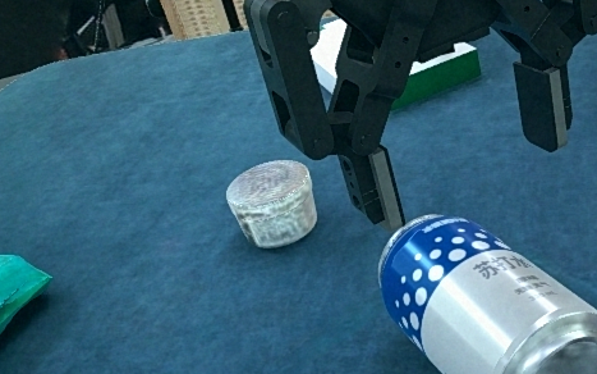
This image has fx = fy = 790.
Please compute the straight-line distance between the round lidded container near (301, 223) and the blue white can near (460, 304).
They're about 195 mm apart.
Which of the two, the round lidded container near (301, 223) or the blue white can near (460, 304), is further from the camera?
It's the round lidded container.
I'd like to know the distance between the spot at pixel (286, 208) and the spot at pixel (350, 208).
Roughly 56 mm in a straight line.
